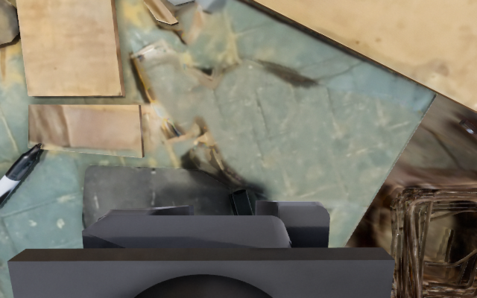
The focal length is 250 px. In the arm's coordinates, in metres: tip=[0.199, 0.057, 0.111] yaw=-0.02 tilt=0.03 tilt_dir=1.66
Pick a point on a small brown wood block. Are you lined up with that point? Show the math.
Small brown wood block: at (103, 137)
Where the gripper would land: (228, 186)
Gap right in the picture ≈ -0.111 m
Gap up in the picture ≈ 0.047 m
Picture right, in the arm's axes = (cos(yaw), sin(yaw)) = (cos(-0.02), sin(-0.02)) = (1.000, -0.020)
Picture up, in the arm's axes = (-sin(yaw), cos(yaw)) = (0.020, 1.000)
Move = gap right × picture right + gap up × picture up = -0.111 × (1.000, -0.020) + 0.047 × (0.020, 1.000) = (-0.110, 0.049) m
Target = tip + move = (0.199, 0.057) + (-0.110, 0.049) = (0.089, 0.106) m
Distance to move = √((-0.110)² + 0.049²) = 0.120 m
Lined up (within 0.02 m)? 0.120 ≥ 0.02, so no
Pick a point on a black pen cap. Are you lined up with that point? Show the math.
Black pen cap: at (235, 200)
Where the gripper would land: (228, 186)
Gap right in the picture ≈ 0.007 m
Gap up in the picture ≈ -0.009 m
Picture right, in the arm's axes = (cos(yaw), sin(yaw)) = (cos(-0.02), sin(-0.02)) = (1.000, -0.020)
Picture up, in the arm's axes = (-sin(yaw), cos(yaw)) = (0.020, 1.000)
Move = gap right × picture right + gap up × picture up = 0.007 × (1.000, -0.020) + (-0.009) × (0.020, 1.000) = (0.007, -0.009) m
Target = tip + move = (0.199, 0.057) + (0.007, -0.009) = (0.206, 0.048) m
Distance to move = √(0.007² + (-0.009)²) = 0.011 m
Lined up (within 0.02 m)? 0.011 < 0.02, so yes
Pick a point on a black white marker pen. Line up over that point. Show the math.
Black white marker pen: at (31, 157)
Where the gripper would land: (228, 186)
Gap right in the picture ≈ -0.174 m
Gap up in the picture ≈ 0.029 m
Picture right, in the arm's axes = (cos(yaw), sin(yaw)) = (cos(-0.02), sin(-0.02)) = (1.000, -0.020)
Picture up, in the arm's axes = (-sin(yaw), cos(yaw)) = (0.020, 1.000)
Move = gap right × picture right + gap up × picture up = -0.174 × (1.000, -0.020) + 0.029 × (0.020, 1.000) = (-0.173, 0.032) m
Target = tip + move = (0.199, 0.057) + (-0.173, 0.032) = (0.026, 0.089) m
Distance to move = √((-0.173)² + 0.032²) = 0.176 m
Lined up already (within 0.02 m)? 0.176 ≥ 0.02, so no
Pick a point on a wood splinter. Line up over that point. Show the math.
Wood splinter: at (167, 18)
Where the gripper would land: (228, 186)
Gap right in the picture ≈ -0.050 m
Gap up in the picture ≈ 0.147 m
Picture right, in the arm's axes = (cos(yaw), sin(yaw)) = (cos(-0.02), sin(-0.02)) = (1.000, -0.020)
Picture up, in the arm's axes = (-sin(yaw), cos(yaw)) = (0.020, 1.000)
Move = gap right × picture right + gap up × picture up = -0.050 × (1.000, -0.020) + 0.147 × (0.020, 1.000) = (-0.047, 0.148) m
Target = tip + move = (0.199, 0.057) + (-0.047, 0.148) = (0.152, 0.205) m
Distance to move = √((-0.047)² + 0.148²) = 0.155 m
Lined up already (within 0.02 m)? 0.155 ≥ 0.02, so no
